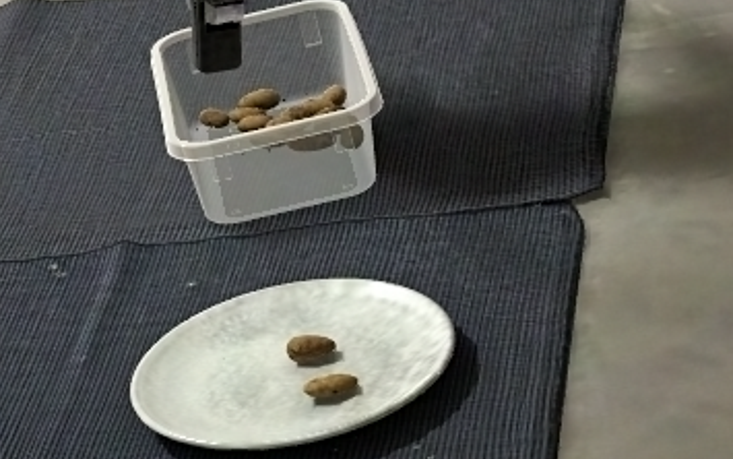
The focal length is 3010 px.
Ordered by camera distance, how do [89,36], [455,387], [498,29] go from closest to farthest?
[455,387]
[498,29]
[89,36]

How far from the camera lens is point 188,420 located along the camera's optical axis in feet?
4.103

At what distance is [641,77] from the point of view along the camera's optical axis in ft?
4.916

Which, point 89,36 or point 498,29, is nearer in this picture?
point 498,29

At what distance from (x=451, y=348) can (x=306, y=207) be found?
198mm

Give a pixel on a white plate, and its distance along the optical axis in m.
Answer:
(219, 362), 1.296 m

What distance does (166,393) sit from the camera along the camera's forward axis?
1273mm

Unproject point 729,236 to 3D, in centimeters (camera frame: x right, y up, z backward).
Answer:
(16.0, -0.3, -132.9)

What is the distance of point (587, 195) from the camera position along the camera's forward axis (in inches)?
54.81

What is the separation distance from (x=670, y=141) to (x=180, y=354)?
0.899 feet

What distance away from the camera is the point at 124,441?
4.140 ft

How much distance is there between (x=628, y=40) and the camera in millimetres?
1543

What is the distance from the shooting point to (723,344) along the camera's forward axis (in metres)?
1.245

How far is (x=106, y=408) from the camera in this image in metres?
1.291

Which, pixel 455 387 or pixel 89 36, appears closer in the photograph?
pixel 455 387

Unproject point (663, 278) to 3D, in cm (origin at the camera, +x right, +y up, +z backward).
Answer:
(12.9, -2.1, -130.6)

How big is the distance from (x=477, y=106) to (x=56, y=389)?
296mm

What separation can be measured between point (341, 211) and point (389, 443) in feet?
0.734
